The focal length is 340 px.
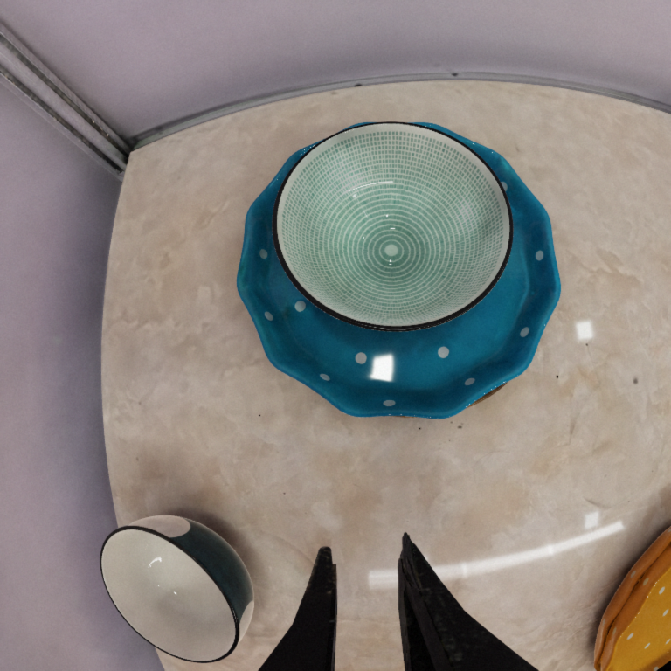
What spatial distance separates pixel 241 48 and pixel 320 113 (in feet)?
0.363

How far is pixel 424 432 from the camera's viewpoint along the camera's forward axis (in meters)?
0.209

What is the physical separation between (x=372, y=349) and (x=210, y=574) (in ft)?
0.540

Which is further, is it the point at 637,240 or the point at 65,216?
the point at 65,216

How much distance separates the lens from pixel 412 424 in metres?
0.211

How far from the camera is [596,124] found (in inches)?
8.75

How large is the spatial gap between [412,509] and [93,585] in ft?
1.095

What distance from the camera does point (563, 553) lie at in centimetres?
17.7

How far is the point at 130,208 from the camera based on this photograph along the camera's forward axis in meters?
0.279

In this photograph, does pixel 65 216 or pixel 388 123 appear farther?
pixel 65 216

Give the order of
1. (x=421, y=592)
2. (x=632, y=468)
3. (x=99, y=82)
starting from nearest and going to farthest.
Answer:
(x=421, y=592) → (x=632, y=468) → (x=99, y=82)

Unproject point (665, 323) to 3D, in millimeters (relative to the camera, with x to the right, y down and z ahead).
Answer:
(277, -10, 188)

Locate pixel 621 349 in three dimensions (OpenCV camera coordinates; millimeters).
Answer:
(218, 11, 194)

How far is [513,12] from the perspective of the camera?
18.6cm

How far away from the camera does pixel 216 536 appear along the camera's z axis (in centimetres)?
18.9

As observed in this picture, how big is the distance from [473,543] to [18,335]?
1.329 feet

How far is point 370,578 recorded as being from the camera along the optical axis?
197 millimetres
